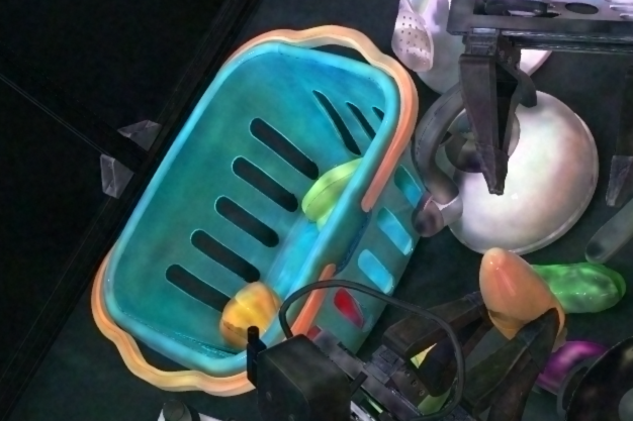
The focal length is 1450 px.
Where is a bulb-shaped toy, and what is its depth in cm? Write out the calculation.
Pixel: (511, 312)
Opposite edges: (496, 327), (543, 279)
Size in pixels = √((543 − 496)² + (327 − 279)²) = 67 px
True size ≈ 3.8 cm
Distance from the camera = focal length × true size ÷ size in pixels = 1450 × 3.8 ÷ 67 = 82.2 cm
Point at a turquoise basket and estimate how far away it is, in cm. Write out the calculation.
Pixel: (152, 315)
Opposite edges: (180, 390), (381, 52)
Size in pixels = √((381 − 180)² + (390 − 52)²) = 393 px
True size ≈ 27.0 cm
Distance from the camera = focal length × true size ÷ size in pixels = 1450 × 27.0 ÷ 393 = 99.6 cm
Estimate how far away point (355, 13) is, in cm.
123.9
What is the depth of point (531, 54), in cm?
110.8
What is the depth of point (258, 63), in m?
1.09
